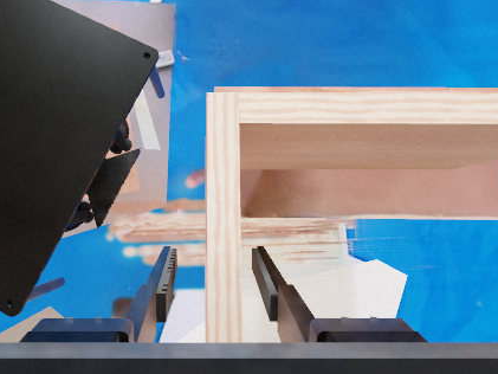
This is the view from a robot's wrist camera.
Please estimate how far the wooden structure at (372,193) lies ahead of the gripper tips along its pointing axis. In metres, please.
0.112 m

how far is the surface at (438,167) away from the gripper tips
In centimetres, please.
22.1 cm

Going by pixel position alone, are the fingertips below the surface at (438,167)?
Yes

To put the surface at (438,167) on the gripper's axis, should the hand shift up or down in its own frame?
Up

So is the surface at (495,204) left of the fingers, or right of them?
Right

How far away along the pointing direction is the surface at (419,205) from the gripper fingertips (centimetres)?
10.9 cm

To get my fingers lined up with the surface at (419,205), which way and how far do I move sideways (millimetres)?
Right 181 mm

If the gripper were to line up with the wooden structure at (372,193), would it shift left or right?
Right

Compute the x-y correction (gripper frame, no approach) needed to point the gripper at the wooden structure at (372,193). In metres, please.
Right 0.141 m / up 0.015 m

